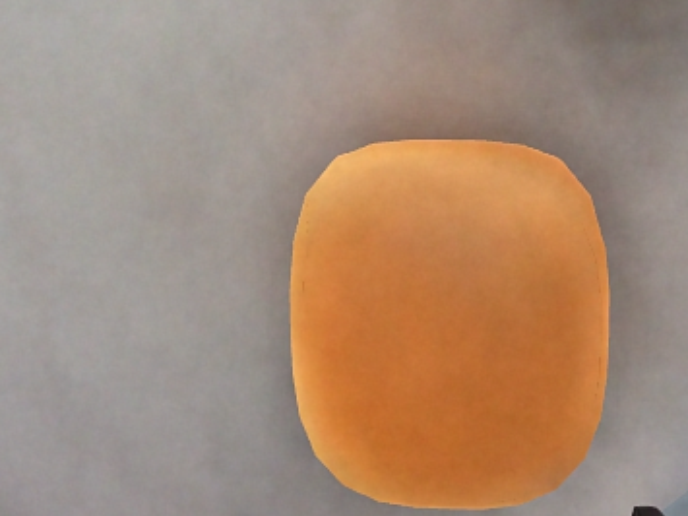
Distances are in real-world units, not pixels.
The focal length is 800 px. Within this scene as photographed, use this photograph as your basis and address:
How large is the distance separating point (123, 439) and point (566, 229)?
11.0cm

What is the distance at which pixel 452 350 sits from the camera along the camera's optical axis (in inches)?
4.29

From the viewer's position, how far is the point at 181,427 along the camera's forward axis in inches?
6.85

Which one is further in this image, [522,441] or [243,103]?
[243,103]

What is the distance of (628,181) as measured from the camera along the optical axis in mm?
152

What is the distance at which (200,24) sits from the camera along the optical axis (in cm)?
15.7

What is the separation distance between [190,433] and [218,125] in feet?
0.210

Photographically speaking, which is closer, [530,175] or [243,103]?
[530,175]

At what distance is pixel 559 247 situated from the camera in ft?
0.355

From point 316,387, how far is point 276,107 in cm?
6.3

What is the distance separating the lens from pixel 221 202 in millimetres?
164

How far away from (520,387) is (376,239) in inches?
1.12

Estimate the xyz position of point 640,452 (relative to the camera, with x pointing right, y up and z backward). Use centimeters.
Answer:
(6.2, -4.1, -16.2)

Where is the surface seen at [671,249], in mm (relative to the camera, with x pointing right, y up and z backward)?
(65, 2, -154)

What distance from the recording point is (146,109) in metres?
0.162

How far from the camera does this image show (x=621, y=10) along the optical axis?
0.480ft
